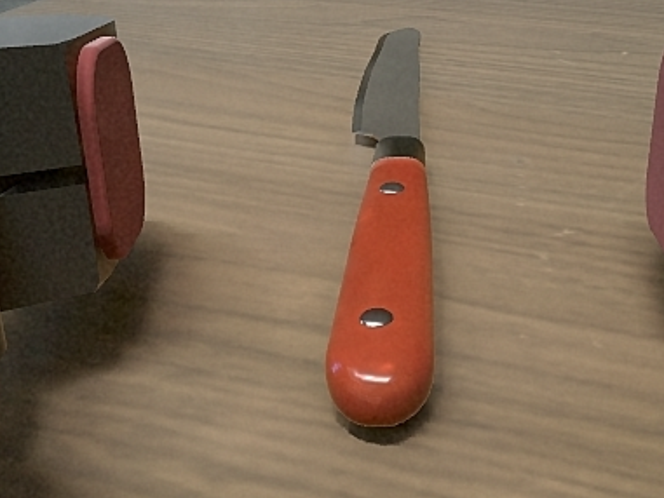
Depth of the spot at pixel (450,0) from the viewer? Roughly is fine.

about 35 cm

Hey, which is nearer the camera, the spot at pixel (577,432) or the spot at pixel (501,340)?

the spot at pixel (577,432)

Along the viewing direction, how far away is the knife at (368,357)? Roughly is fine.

about 13 cm

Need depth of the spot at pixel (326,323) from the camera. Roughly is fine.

about 16 cm

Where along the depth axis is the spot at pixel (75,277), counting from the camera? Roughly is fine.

about 14 cm

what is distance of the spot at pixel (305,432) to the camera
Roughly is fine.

about 13 cm

